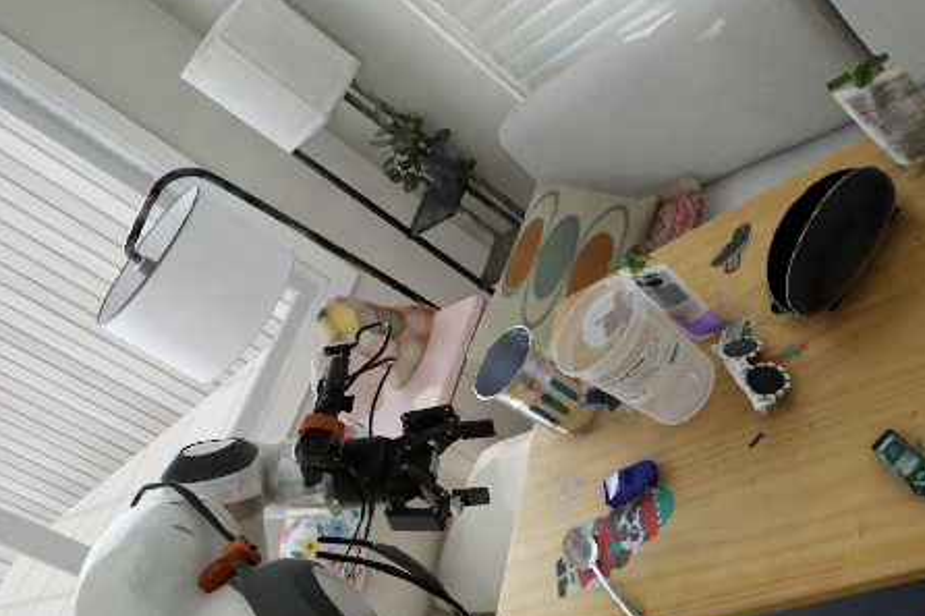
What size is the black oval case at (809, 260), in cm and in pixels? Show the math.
Actual size ≈ 17.3 cm
Edge pixels: (775, 312), (872, 165)
Size in the image = √((872 - 775)² + (312 - 165)²) = 176 px
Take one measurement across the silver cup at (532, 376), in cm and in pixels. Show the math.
Actual size ≈ 14.4 cm
Edge pixels: (485, 353), (595, 408)
Size in the image = √((595 - 485)² + (408 - 353)²) = 123 px
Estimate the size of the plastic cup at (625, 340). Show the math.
Actual size ≈ 16.7 cm
Edge pixels: (570, 313), (713, 384)
Size in the image = √((713 - 570)² + (384 - 313)²) = 160 px
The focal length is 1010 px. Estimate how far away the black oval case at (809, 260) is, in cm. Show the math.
Depth = focal length × actual size / size in the image = 1010 × 17.3 / 176 = 99.3 cm
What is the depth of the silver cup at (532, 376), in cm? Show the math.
Depth = focal length × actual size / size in the image = 1010 × 14.4 / 123 = 118.2 cm
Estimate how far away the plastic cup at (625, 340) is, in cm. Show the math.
Depth = focal length × actual size / size in the image = 1010 × 16.7 / 160 = 105.4 cm
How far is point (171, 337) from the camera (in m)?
2.132
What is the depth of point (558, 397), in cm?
114.5
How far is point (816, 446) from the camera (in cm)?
90.1
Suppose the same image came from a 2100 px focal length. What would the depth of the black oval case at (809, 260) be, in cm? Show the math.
Depth = focal length × actual size / size in the image = 2100 × 17.3 / 176 = 206.4 cm
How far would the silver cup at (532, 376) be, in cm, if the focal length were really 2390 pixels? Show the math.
Depth = focal length × actual size / size in the image = 2390 × 14.4 / 123 = 279.8 cm
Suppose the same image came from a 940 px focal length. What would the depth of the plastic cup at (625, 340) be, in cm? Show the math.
Depth = focal length × actual size / size in the image = 940 × 16.7 / 160 = 98.1 cm
